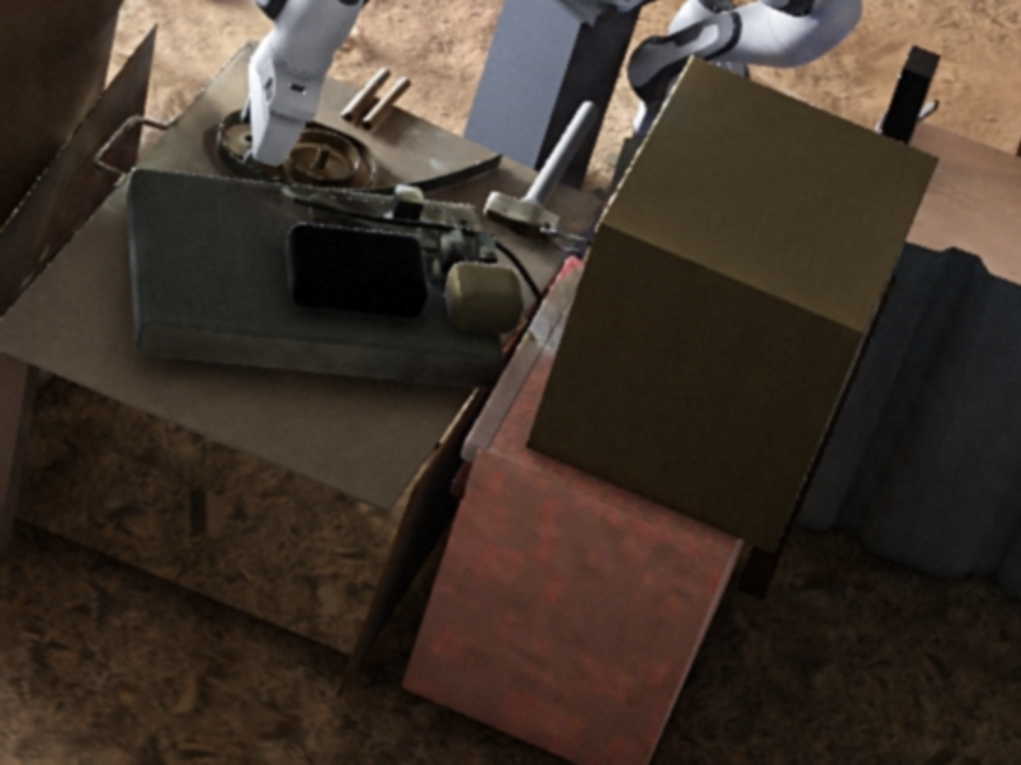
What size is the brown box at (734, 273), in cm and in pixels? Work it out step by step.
Physical span ~ 50.9 cm
Endpoints: (641, 497), (806, 103)
Span in the image = sqrt((806 - 641)**2 + (497 - 103)**2) = 427 px
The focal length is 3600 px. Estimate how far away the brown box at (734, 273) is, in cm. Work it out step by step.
Depth = focal length * physical span / span in the image = 3600 * 50.9 / 427 = 429.1 cm
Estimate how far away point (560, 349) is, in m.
4.186
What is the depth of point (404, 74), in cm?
559.7
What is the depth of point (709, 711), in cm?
466.6
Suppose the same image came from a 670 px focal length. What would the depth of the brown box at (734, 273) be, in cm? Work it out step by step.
Depth = focal length * physical span / span in the image = 670 * 50.9 / 427 = 79.9 cm
